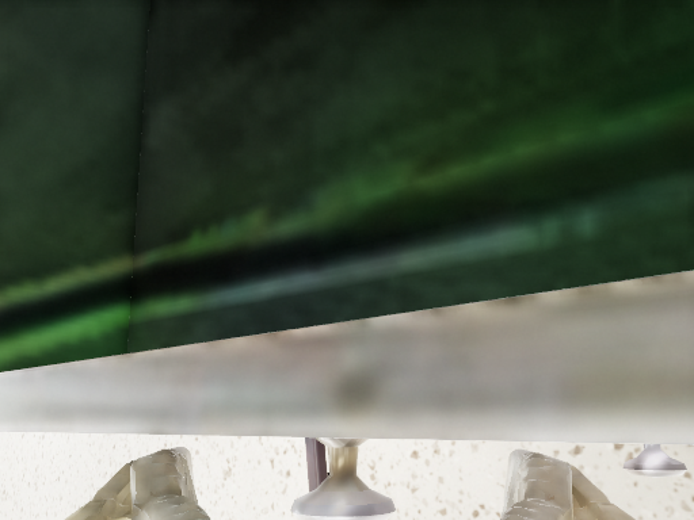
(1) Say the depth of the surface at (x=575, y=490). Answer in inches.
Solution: Maybe 5.5in.
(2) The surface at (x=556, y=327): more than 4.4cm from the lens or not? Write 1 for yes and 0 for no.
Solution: 1
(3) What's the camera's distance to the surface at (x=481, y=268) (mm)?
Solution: That's 235mm.
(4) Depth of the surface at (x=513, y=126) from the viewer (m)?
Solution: Roughly 0.235m from the viewpoint.
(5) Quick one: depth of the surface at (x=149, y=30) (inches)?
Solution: 17.7in.
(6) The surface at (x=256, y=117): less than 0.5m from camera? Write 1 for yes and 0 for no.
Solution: 1
